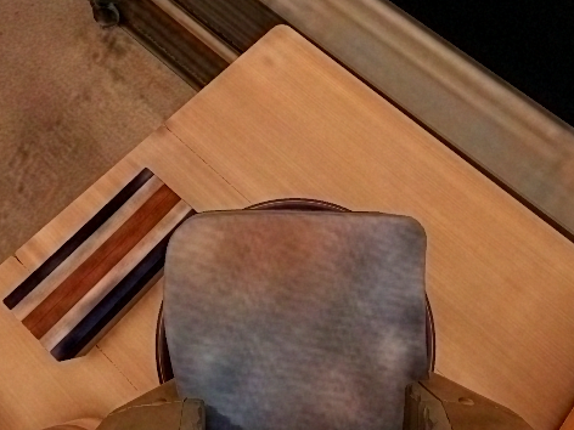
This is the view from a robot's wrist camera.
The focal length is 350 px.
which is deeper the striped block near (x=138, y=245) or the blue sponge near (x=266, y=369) The striped block.
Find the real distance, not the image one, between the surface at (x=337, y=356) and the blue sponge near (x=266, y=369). 0.018m.
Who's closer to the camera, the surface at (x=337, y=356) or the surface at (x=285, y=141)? The surface at (x=337, y=356).
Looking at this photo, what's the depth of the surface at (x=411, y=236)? 0.088m.
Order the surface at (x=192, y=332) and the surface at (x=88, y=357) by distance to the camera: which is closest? The surface at (x=192, y=332).
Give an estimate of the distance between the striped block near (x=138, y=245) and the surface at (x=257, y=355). 0.181m.
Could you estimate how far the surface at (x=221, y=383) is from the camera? 0.084m.
